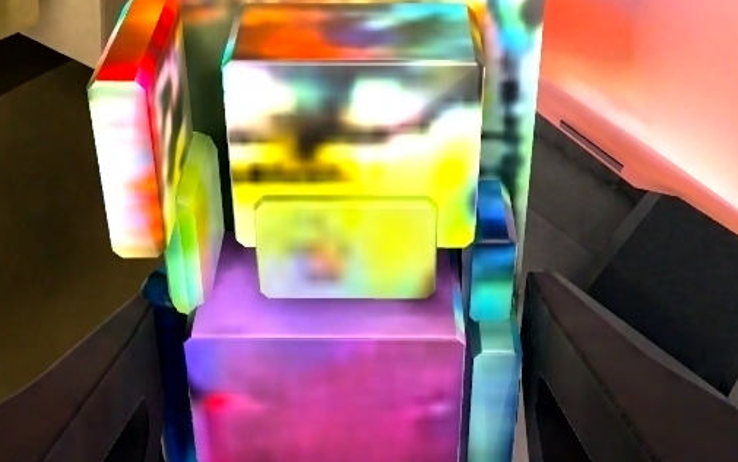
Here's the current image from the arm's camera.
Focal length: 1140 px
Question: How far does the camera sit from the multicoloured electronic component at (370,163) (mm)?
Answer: 130 mm

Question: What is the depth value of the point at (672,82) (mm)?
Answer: 439 mm

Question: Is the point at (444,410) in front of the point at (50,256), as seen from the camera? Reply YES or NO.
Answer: YES

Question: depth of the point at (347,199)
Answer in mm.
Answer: 131 mm

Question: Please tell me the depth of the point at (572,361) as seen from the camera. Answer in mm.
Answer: 123 mm

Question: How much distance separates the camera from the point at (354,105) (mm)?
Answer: 126 mm

